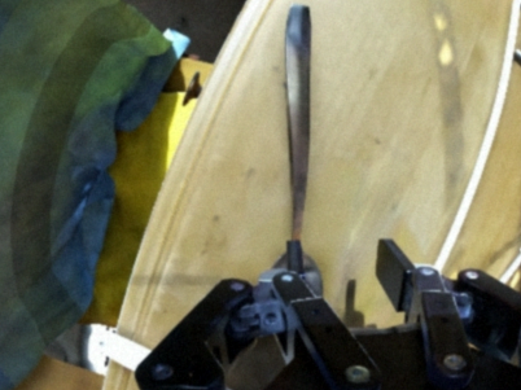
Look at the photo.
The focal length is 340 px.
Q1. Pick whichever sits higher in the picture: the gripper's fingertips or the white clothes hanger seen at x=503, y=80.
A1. the white clothes hanger seen at x=503, y=80

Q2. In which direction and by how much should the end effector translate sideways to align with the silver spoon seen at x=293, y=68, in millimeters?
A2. left: 23 millimeters

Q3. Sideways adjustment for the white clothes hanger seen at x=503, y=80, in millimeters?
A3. right: 146 millimeters

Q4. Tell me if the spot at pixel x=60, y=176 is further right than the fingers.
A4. no

